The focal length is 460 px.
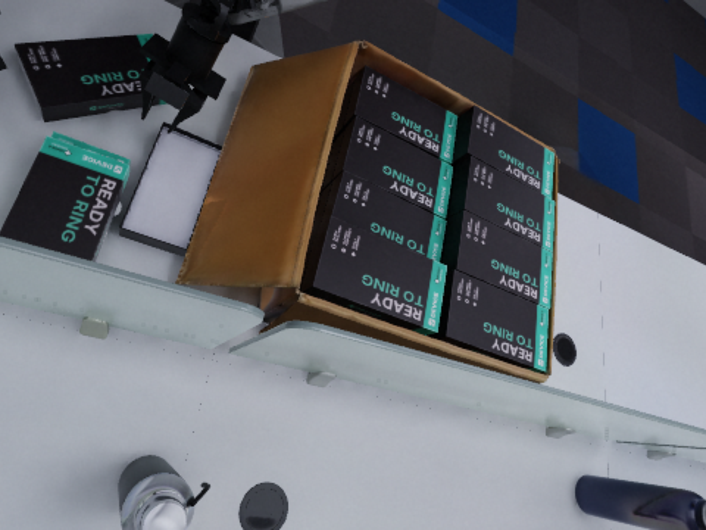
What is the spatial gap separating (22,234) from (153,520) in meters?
0.386

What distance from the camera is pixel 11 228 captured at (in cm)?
55.9

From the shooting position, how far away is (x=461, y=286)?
2.280 feet

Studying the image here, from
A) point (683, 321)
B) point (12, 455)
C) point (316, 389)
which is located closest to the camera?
point (12, 455)

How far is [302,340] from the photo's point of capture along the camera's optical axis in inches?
20.48

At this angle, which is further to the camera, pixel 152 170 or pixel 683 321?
pixel 683 321

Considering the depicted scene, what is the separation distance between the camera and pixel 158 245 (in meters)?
0.695

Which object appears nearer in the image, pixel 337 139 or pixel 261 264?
pixel 261 264

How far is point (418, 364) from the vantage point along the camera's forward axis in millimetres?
542

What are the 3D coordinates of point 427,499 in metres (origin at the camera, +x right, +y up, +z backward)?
(0.130, -0.412, -0.809)

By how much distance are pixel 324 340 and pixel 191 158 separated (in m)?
0.429

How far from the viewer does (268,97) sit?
761mm

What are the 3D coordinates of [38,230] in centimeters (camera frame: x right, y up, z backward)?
(-39.5, 4.4, -57.2)

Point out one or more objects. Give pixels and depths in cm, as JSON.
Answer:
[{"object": "brown cardboard carton", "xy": [266, 227], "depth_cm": 63.9}, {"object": "shallow tray", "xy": [168, 190], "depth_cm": 72.0}]

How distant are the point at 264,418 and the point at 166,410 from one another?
14.5 centimetres

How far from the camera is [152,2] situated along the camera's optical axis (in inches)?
32.06

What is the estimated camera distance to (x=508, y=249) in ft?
2.498

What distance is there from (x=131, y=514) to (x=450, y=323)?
1.475 feet
